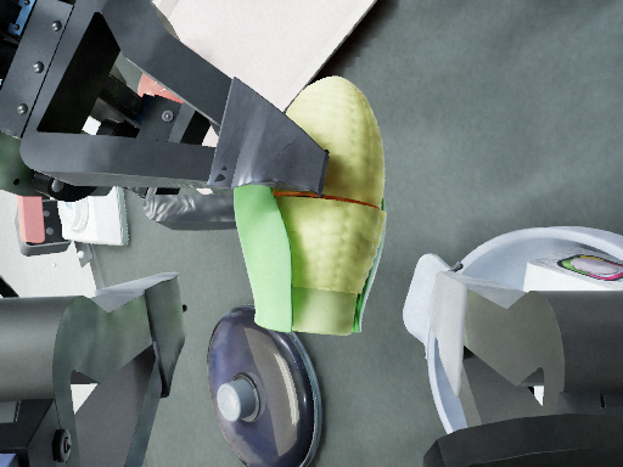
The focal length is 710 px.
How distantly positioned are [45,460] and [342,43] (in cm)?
32.5

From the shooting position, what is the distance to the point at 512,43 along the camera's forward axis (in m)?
0.33

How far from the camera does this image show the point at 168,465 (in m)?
0.60

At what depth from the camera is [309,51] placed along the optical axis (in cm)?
42.2

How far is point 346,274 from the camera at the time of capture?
20.4 centimetres

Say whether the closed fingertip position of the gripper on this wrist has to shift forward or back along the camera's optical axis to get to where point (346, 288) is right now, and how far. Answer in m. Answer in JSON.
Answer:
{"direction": "forward", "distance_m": 0.020}

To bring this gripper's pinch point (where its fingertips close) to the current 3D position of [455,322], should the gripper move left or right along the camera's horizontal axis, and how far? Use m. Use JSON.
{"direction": "right", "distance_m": 0.033}

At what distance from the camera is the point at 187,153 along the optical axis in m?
0.19

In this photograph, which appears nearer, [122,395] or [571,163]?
[122,395]

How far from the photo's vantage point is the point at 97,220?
23.47 inches

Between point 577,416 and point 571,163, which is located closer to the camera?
point 577,416

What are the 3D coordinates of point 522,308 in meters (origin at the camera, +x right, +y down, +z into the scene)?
(0.036, 0.013, 0.121)

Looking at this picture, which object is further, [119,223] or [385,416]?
[119,223]

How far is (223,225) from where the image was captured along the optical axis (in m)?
0.27

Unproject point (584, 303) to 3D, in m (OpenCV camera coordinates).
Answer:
(0.042, 0.011, 0.110)

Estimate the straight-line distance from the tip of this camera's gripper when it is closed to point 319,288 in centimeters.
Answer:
1.8

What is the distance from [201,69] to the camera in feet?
0.63

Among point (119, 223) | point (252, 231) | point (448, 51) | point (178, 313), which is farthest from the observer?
point (119, 223)

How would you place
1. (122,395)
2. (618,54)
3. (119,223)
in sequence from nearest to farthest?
(122,395) → (618,54) → (119,223)

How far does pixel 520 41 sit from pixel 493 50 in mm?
14

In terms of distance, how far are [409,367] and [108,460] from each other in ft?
0.90

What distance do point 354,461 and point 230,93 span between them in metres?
0.30

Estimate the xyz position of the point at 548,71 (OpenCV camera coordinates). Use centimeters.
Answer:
(10.5, -7.2, 31.7)

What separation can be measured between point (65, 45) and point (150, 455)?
1.653ft

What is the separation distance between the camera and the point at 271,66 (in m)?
0.45

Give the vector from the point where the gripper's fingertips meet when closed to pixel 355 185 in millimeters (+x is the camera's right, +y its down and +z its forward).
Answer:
(13, -30, 19)
